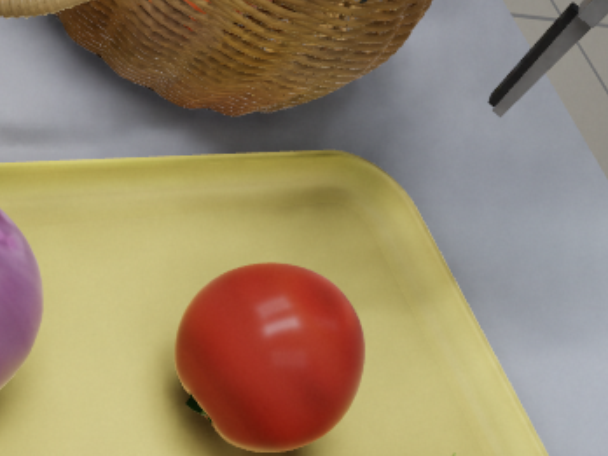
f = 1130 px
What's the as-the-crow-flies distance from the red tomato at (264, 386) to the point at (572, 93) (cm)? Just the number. 194.7
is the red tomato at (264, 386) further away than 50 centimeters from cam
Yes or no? no
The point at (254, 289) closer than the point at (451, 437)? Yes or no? yes
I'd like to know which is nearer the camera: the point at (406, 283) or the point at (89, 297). point at (89, 297)
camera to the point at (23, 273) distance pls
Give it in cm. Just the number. 36.1
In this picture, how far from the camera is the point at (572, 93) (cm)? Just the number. 223.4
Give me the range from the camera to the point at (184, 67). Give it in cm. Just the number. 49.1
